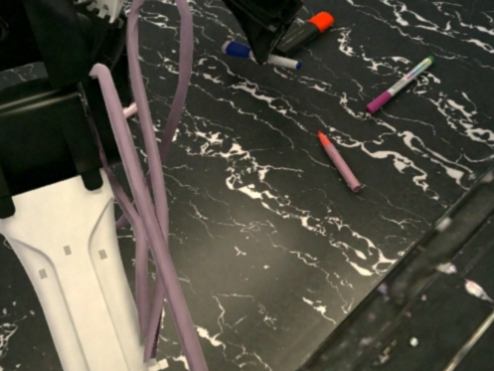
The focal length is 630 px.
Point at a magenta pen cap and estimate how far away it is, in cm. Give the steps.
Pixel: (378, 103)
Edges: (366, 112), (389, 92)
Size in the image = √((389 - 366)² + (112 - 92)²) = 30 px
Physical size ≈ 4.0 cm
Depth = focal length × physical size / size in the image = 630 × 4.0 / 30 = 84.0 cm
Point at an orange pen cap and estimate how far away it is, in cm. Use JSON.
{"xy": [319, 21], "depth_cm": 90.9}
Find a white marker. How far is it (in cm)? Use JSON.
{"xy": [284, 62], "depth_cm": 82.0}
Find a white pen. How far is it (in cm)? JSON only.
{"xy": [395, 89], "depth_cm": 81.8}
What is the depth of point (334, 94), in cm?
83.0
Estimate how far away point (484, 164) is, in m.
0.742
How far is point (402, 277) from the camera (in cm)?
65.3
